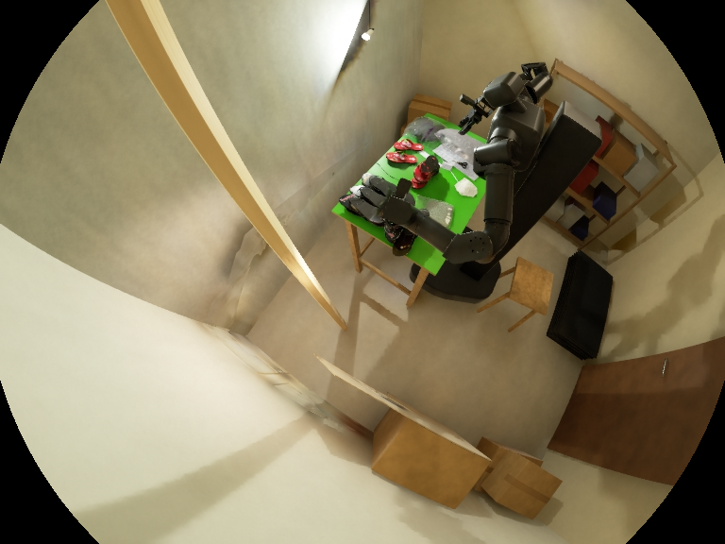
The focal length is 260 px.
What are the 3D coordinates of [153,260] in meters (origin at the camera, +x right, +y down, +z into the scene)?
(-0.894, -0.050, 0.864)

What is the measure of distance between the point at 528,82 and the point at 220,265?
1730 mm

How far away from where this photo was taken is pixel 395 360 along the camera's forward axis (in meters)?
1.80

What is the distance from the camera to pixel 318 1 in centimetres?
72.3

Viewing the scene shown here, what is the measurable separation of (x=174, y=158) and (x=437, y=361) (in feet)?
6.40

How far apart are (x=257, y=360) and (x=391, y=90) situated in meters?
2.24

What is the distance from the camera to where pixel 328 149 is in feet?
5.16

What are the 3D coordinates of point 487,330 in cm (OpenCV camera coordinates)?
(96.7, 44.9, 182.4)

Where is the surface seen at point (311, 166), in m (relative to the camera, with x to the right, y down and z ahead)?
(-0.319, -0.666, 1.537)

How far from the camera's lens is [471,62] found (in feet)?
5.06

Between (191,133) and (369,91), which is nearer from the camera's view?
(191,133)

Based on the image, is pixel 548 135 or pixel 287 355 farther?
pixel 287 355

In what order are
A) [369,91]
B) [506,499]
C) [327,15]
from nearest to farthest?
[327,15]
[506,499]
[369,91]

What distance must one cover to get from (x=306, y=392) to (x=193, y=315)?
2.899ft

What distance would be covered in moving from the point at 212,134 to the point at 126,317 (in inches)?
31.73

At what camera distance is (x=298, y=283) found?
204.9 cm

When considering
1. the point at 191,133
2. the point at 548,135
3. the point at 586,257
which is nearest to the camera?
the point at 191,133

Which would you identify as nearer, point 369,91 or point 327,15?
point 327,15

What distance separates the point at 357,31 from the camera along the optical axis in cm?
104.3

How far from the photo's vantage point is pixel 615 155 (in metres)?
1.11

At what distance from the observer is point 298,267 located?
2.437 feet

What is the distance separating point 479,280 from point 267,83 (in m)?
1.69

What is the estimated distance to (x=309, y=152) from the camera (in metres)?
1.43
